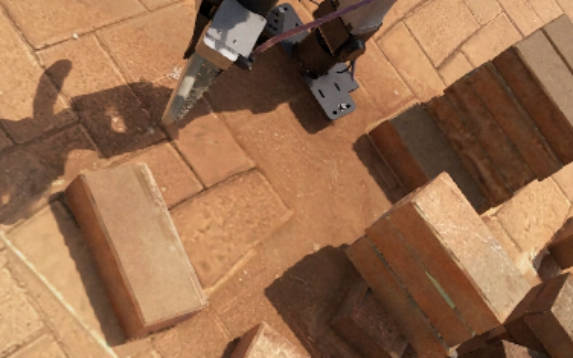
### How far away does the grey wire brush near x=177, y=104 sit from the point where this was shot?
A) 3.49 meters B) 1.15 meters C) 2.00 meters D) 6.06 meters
B)

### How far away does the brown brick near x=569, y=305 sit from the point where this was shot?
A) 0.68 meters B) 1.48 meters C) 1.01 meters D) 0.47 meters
B)

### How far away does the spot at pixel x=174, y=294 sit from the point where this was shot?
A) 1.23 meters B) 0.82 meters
A)

